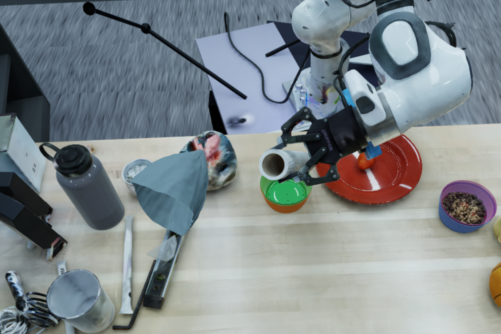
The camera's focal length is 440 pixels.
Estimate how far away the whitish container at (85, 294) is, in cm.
86.1
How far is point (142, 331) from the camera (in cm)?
87.7
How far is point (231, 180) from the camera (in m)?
1.04
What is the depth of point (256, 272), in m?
0.94
